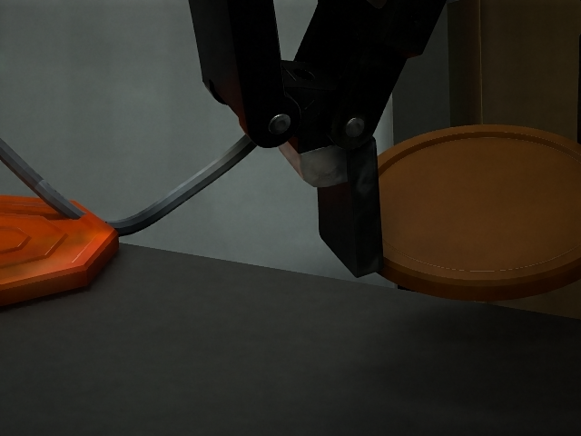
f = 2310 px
Is pixel (12, 308) nearer to the point the photo was taken from than pixel (299, 252)?
yes
Of pixel (180, 179) and pixel (343, 56), is the latter farther from the camera?
no
How far apart, point to point, are pixel (104, 207) and pixel (12, 308), in meters? Tell me briefly.
Measured point to point, pixel (104, 207) and pixel (12, 308) are 0.93 m apart.
